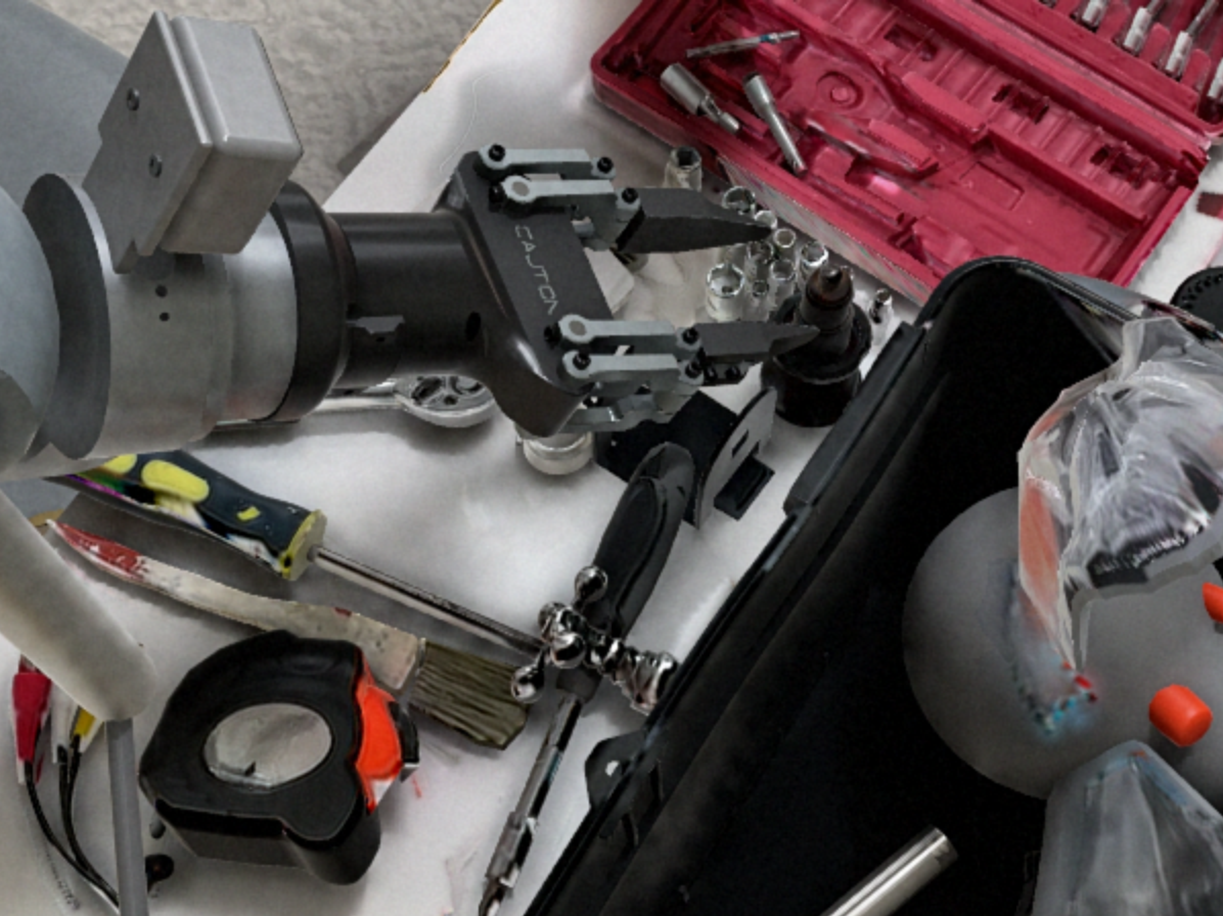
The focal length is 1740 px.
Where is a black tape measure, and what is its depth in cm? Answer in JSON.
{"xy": [244, 726], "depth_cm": 58.9}
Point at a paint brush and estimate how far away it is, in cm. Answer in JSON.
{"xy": [475, 702], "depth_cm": 63.3}
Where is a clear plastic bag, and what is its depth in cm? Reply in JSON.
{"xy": [1101, 544], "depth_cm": 49.0}
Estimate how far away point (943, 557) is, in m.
0.576
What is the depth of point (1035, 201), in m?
0.735
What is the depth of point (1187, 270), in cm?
73.1
